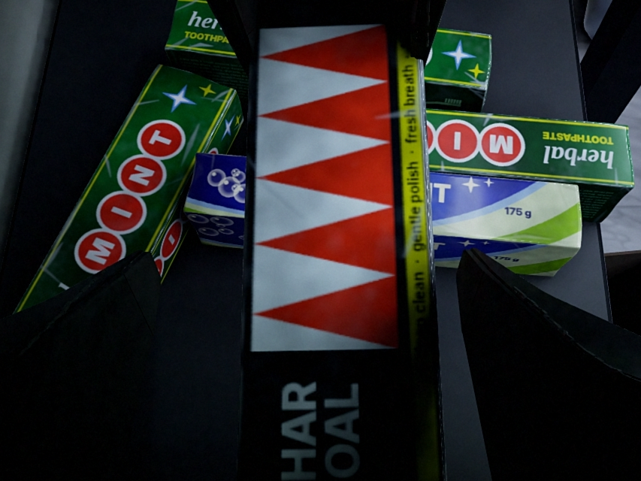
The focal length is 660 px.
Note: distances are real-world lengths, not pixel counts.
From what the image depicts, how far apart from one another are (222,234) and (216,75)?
98mm

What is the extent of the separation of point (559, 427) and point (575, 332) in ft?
0.04

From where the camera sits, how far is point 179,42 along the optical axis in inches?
14.85

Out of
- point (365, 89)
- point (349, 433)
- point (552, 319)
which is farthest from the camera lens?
point (365, 89)

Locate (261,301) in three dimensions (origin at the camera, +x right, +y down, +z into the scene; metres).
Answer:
(-0.014, 0.014, 0.154)

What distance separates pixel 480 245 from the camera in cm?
33.7

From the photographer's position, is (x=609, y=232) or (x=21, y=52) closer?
(x=21, y=52)

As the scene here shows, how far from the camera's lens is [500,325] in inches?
4.62

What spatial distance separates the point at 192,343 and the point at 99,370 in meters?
0.25

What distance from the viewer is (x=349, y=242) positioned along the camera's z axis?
0.515 feet

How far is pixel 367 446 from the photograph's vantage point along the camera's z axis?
0.470 ft

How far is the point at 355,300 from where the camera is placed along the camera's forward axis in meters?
0.15

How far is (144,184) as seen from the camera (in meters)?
0.36

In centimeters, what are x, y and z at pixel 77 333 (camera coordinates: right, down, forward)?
(-3.9, 1.5, 10.7)

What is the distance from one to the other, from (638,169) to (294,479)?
3.823ft

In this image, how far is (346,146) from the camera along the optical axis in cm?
16.4

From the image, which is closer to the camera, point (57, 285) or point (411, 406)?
point (411, 406)
